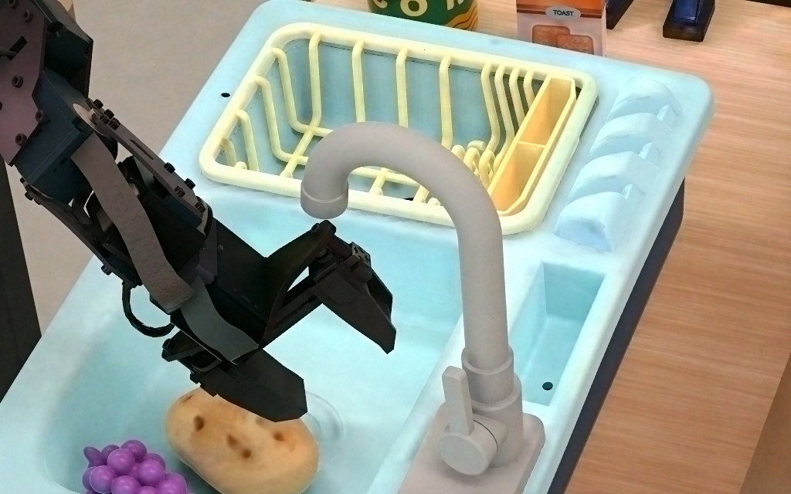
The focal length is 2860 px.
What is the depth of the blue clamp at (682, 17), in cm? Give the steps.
Physical span ≈ 2.5 cm
Opposite edges: (666, 16), (709, 21)
Apparent span = sqrt((709 - 666)^2 + (21 - 16)^2) = 43 px
Distance from the camera = focal length * physical span / apparent span = 2860 * 2.5 / 43 = 166.3 cm
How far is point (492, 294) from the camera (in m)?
1.222
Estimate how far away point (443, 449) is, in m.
1.269
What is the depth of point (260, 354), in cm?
127.6
